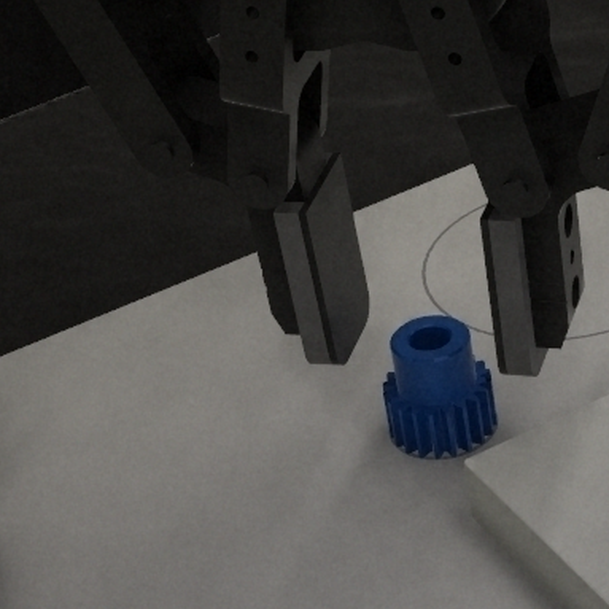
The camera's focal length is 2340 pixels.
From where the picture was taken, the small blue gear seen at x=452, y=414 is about 18.2 in away.
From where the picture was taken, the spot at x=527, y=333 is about 17.2 in away.
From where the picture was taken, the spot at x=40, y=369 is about 20.3 in away.
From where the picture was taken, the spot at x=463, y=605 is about 16.9 in away.
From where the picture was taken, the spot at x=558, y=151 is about 16.4 in away.
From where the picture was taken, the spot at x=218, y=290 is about 20.9 in away.
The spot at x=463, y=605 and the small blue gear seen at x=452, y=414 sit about 1.9 in from each other.
